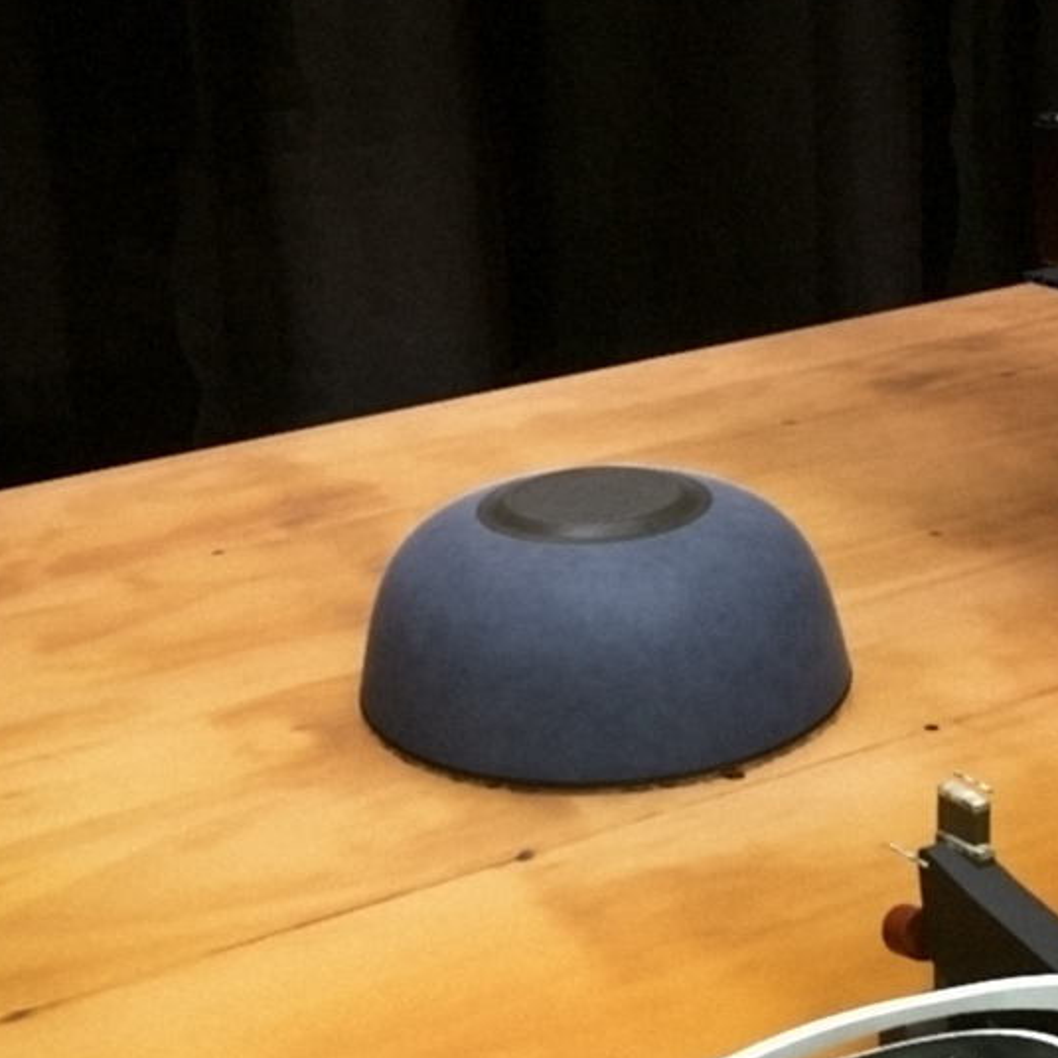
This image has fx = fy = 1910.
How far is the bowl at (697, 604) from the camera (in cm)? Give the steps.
True size ≈ 15.4 cm
Edge pixels: (369, 626), (840, 626)
Size in the image = 840 - 369 = 471 px
Depth = focal length * true size / size in the image = 1910 * 15.4 / 471 = 62.5 cm
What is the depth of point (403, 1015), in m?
0.479
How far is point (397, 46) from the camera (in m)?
0.976
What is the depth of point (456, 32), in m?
0.984
